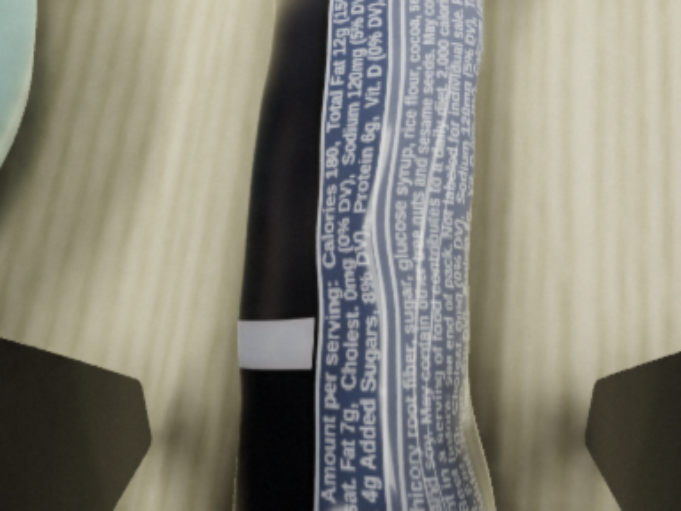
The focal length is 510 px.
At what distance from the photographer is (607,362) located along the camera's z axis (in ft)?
0.258

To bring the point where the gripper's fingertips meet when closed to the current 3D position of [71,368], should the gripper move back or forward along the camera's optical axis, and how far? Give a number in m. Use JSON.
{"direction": "back", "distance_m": 0.017}

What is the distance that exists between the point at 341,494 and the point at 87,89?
8.5 cm

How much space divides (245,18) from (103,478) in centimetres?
8.1

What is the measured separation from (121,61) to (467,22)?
66 millimetres

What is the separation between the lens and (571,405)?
7.8 centimetres

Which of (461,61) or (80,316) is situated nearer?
(461,61)

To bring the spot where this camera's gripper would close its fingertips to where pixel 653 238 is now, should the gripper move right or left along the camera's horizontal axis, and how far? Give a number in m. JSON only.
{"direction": "right", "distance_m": 0.049}

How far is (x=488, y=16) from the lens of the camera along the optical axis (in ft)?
0.307

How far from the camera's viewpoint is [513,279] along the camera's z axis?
8.3 centimetres

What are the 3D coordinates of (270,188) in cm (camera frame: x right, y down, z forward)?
(-1.0, -0.9, 7.1)

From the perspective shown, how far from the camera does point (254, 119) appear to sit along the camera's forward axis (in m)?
0.094

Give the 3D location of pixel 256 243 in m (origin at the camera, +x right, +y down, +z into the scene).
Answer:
(-0.011, -0.002, 0.070)

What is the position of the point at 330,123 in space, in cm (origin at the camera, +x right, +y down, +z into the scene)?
(-0.1, -1.8, 7.0)

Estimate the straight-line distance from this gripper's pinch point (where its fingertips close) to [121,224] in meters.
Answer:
0.054

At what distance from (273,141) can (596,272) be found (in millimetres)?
56

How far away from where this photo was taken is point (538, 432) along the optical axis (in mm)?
78

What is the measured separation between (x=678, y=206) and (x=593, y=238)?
1.6 cm

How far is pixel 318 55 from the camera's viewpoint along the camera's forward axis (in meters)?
0.074

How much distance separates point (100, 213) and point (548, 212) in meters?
0.079

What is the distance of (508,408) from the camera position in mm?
79

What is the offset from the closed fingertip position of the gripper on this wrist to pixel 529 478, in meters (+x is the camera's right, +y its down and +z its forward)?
(0.025, 0.011, 0.000)

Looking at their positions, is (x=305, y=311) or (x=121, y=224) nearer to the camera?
(x=305, y=311)

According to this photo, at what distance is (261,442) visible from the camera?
0.208 ft

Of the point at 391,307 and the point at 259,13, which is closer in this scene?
the point at 391,307
